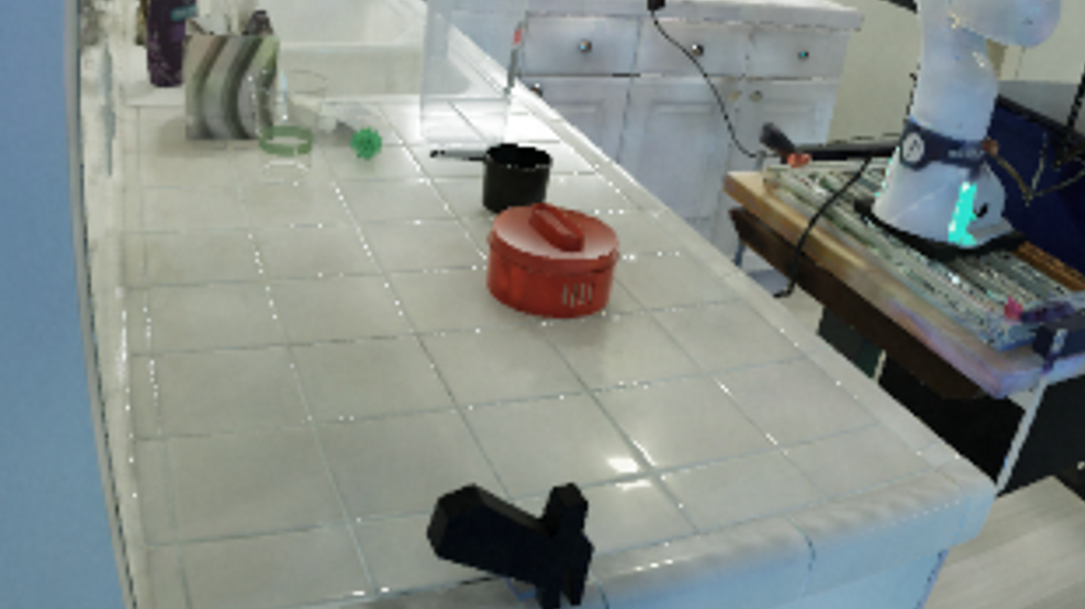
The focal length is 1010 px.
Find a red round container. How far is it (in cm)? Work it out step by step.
Position in the image: (544, 257)
Edges: (487, 260), (619, 260)
Apparent size = 619 - 487 = 132 px
True size: about 12.0 cm
Distance from the camera = focal length * true size / apparent size = 1010 * 12.0 / 132 = 91.8 cm
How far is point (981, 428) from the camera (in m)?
1.48
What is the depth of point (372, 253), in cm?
96.0
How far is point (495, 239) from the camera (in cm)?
90.5
